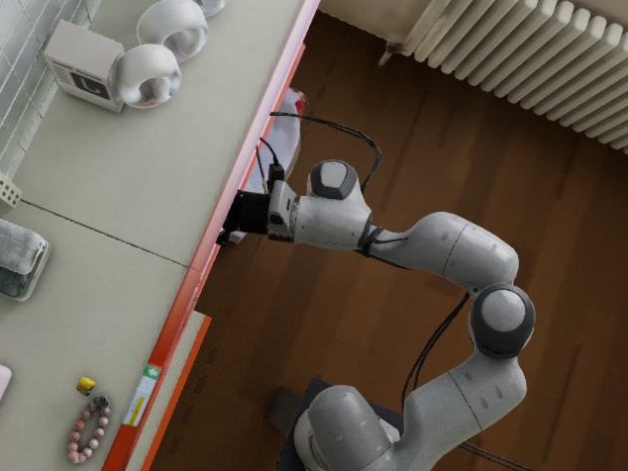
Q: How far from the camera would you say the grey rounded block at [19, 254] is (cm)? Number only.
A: 107.5
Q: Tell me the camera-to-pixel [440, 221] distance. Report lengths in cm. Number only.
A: 134.3
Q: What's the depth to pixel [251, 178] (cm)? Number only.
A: 249.7
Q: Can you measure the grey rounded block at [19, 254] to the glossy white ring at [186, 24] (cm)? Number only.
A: 40.3
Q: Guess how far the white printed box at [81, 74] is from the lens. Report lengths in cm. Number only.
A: 110.9
